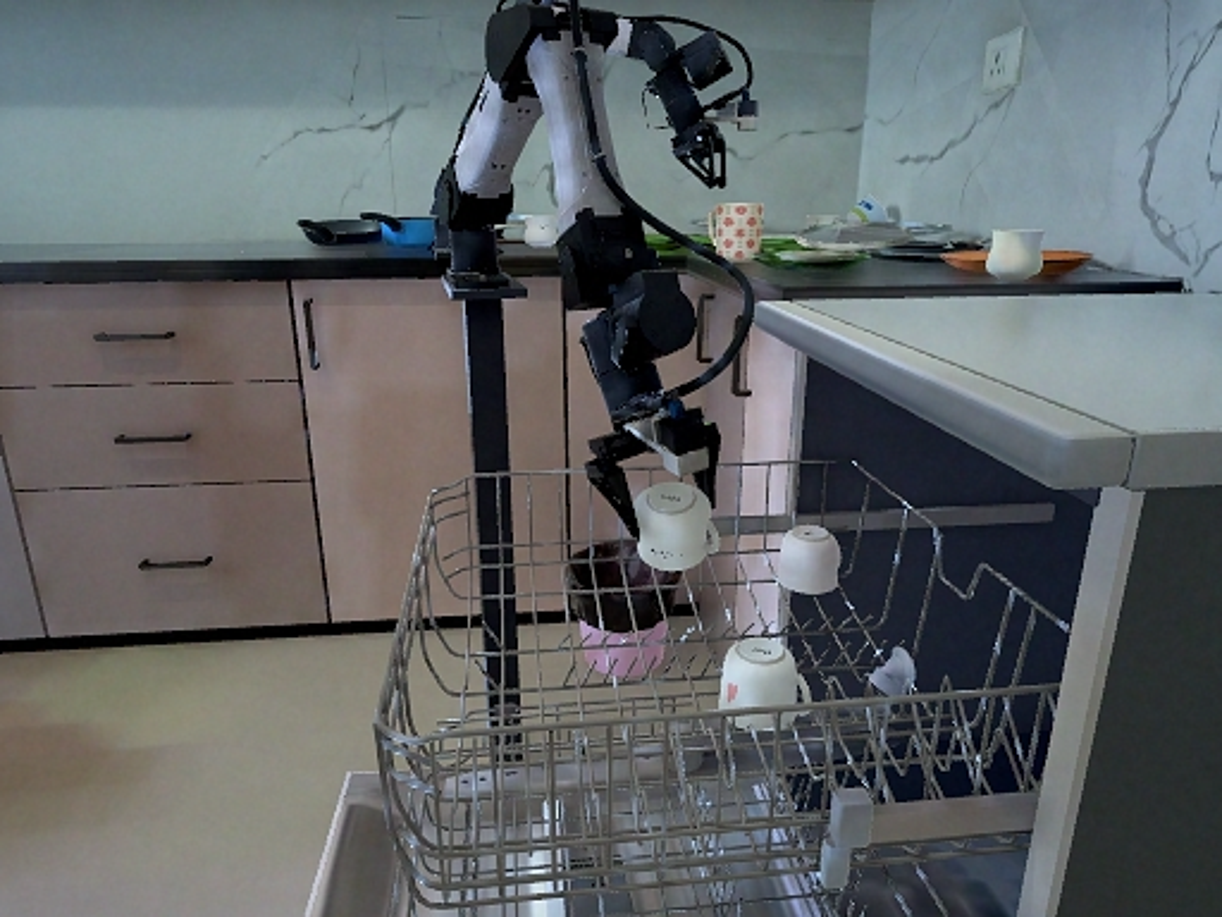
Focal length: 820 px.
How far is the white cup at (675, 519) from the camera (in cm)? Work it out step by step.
True span ≈ 8.4 cm
Opposite edges: (672, 482), (681, 570)
Span in pixels = √((681 − 672)² + (570 − 482)²) = 88 px
Distance from the camera = focal length × true span ÷ span in pixels = 820 × 8.4 ÷ 88 = 78.3 cm
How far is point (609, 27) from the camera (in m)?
0.775
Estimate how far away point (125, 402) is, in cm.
160.1
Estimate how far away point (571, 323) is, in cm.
164.5
